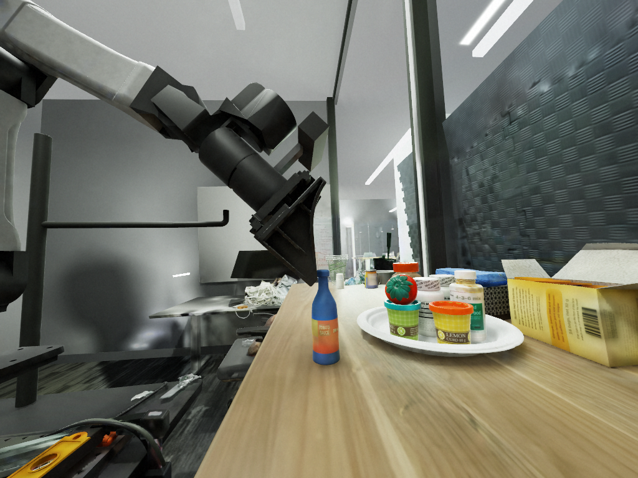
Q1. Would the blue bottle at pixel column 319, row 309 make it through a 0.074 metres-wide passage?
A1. yes

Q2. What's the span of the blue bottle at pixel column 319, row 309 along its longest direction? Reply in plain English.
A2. The true length of the blue bottle at pixel column 319, row 309, not its pixel size, is 0.109 metres.

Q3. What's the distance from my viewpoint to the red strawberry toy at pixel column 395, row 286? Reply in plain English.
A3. The image puts the red strawberry toy at pixel column 395, row 286 at a depth of 0.303 metres.

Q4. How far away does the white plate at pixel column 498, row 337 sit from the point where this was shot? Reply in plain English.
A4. The camera sees the white plate at pixel column 498, row 337 at a depth of 0.284 metres.

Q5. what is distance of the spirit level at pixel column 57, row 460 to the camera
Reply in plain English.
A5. The distance between the camera and the spirit level at pixel column 57, row 460 comes out to 0.273 metres.

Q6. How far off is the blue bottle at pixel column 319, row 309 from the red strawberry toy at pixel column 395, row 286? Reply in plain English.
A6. Going straight from the red strawberry toy at pixel column 395, row 286 to the blue bottle at pixel column 319, row 309 covers 0.116 metres.

